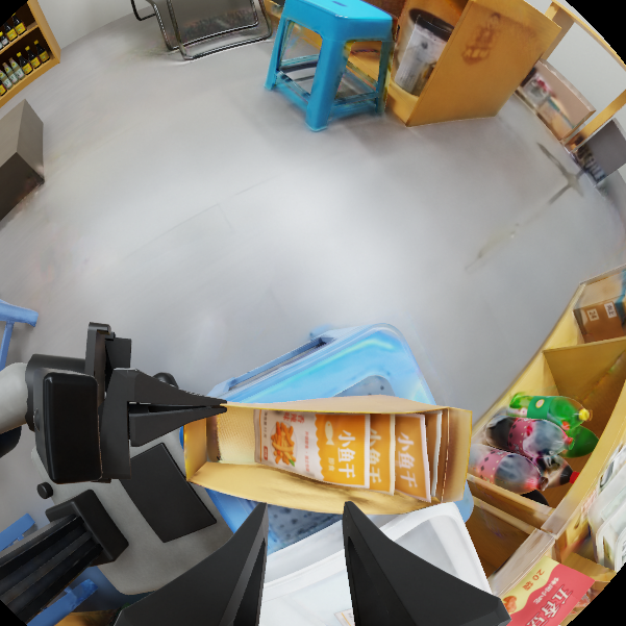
Need the closer of the bright blue stool at pixel [322, 10] and the light blue plastic stool at pixel [335, 375] to the camera.

the light blue plastic stool

For this image, determine the depth of the surface at [319, 385]. Report lengths in cm.

27.7 cm

In this image, which is closer: the orange snack packet at pixel [410, 456] or the surface at [199, 609]?

the surface at [199, 609]

Tell me the distance from the viewpoint to the soda bottle at pixel [543, 441]. Report lengths in cm.

48.4 cm

So how much further back is the surface at [140, 572] than the surface at [425, 460], then? Report lengths in cm.

21.2 cm

What's the range from the camera to the surface at [205, 480]? Report lengths in cm.

19.5 cm

